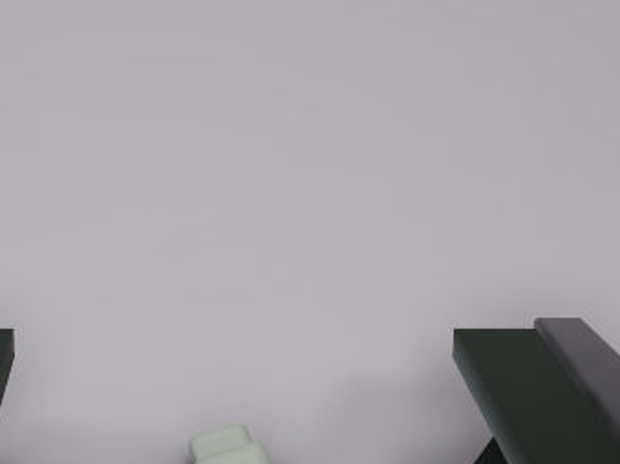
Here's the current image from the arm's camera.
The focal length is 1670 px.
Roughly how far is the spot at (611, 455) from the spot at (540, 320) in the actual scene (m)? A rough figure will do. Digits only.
0.03

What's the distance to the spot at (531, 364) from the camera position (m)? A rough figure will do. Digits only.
0.14

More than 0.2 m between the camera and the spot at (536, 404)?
No.

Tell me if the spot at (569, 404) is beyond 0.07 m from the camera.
Yes.

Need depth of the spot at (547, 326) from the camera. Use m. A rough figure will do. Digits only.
0.15

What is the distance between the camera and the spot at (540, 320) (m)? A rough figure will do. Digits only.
0.15

